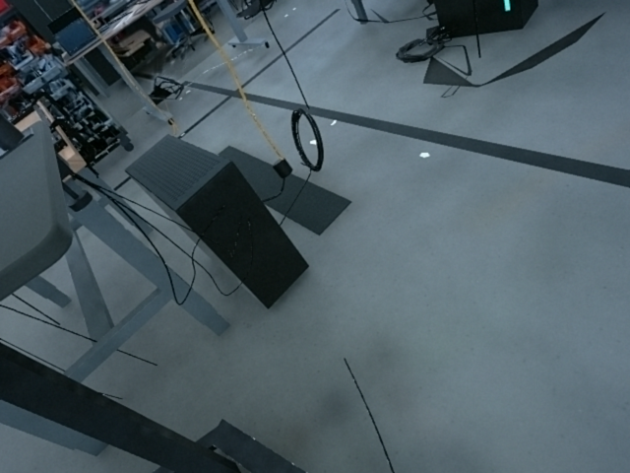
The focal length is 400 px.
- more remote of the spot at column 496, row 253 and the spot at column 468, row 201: The spot at column 468, row 201
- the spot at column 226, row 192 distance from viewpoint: 1.2 meters
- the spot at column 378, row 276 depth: 1.4 meters
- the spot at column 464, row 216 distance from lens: 1.4 meters
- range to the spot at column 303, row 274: 1.6 meters
